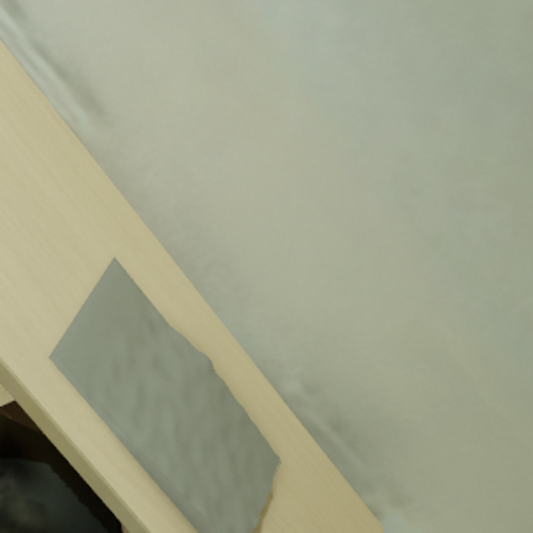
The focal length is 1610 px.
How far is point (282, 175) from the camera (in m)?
1.43
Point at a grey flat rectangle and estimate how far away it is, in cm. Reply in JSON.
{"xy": [153, 370], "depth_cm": 139.5}
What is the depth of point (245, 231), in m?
1.48
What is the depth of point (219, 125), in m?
1.42
